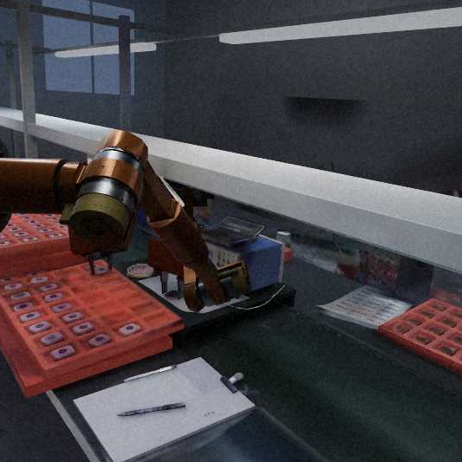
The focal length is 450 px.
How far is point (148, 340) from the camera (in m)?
1.069
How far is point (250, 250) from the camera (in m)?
1.299
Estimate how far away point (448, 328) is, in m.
1.295
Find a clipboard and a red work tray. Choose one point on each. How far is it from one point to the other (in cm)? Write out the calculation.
Clipboard: pixel (129, 443), depth ≈ 80.8 cm
Red work tray: pixel (109, 298), depth ≈ 122.0 cm
Offset in the image plane ≈ 25.2 cm
Depth offset = 122.0 − 80.8 = 41.2 cm
Total distance = √(offset in the image plane² + depth offset²) = √(25.2² + 41.2²) = 48.3 cm
